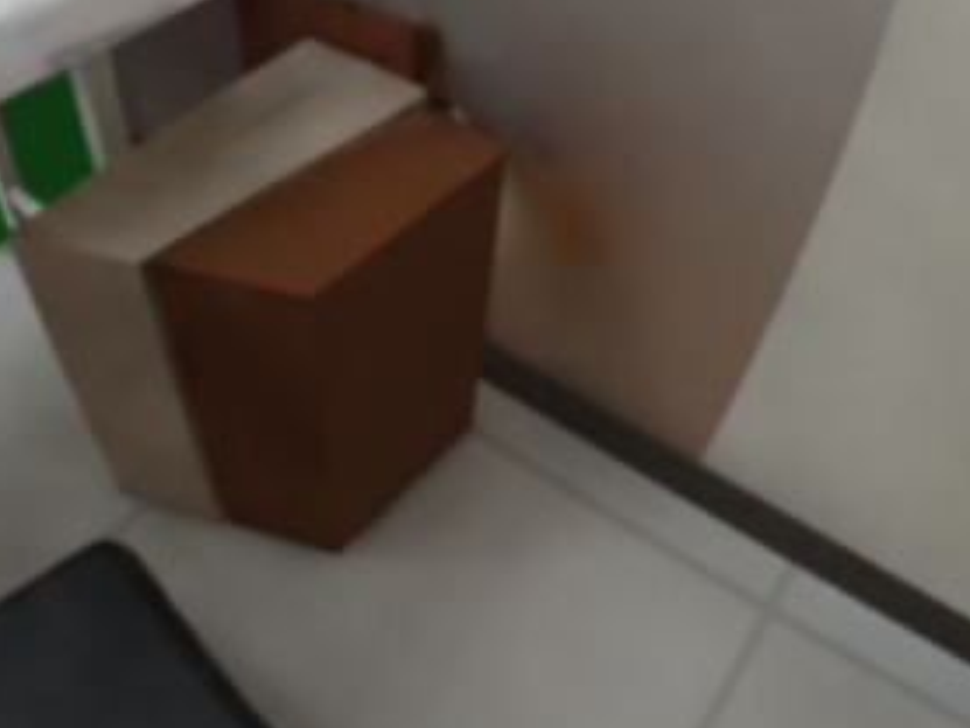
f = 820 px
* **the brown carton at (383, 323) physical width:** 40.1 centimetres
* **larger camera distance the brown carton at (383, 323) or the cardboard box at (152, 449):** the cardboard box
